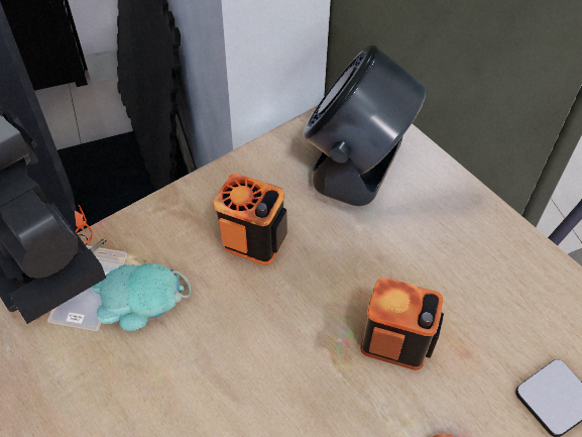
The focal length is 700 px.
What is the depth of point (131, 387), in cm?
80.2
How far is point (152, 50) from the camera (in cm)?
164.6
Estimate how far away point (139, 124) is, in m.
1.985
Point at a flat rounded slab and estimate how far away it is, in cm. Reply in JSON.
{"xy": [544, 398], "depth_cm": 77.3}
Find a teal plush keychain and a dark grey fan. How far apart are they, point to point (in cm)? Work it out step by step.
Teal plush keychain: at (144, 291), depth ≈ 82.9 cm
Dark grey fan: at (356, 142), depth ≈ 85.1 cm
Gap in the image plane ≈ 31.2 cm
Depth gap = 85.1 − 82.9 = 2.2 cm
Total distance = √(gap in the image plane² + depth gap²) = √(31.2² + 2.2²) = 31.3 cm
